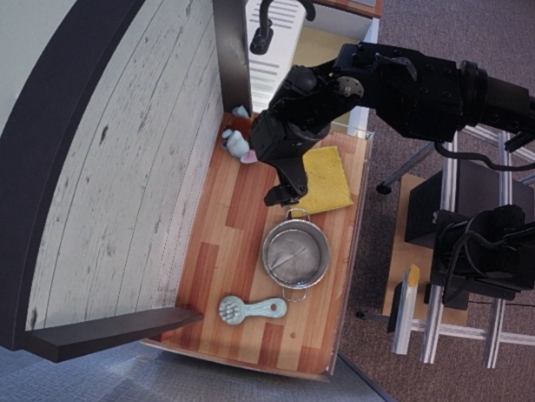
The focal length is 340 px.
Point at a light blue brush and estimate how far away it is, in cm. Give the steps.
Location: (234, 314)
Edge pixels: (218, 310), (286, 310)
Span in pixels = 286 - 218 = 68 px
Real span ≈ 9.7 cm
Depth = focal length * real span / span in pixels = 340 * 9.7 / 68 = 48.5 cm
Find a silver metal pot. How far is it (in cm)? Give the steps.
Location: (291, 244)
Edge pixels: (269, 232), (322, 277)
Span in pixels = sqrt((322 - 269)^2 + (277 - 232)^2) = 70 px
Real span ≈ 9.8 cm
Depth = focal length * real span / span in pixels = 340 * 9.8 / 70 = 47.6 cm
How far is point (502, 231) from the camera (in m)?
0.41
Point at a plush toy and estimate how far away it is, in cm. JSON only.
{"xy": [239, 139], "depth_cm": 47.7}
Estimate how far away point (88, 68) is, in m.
0.13
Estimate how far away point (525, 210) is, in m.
0.68
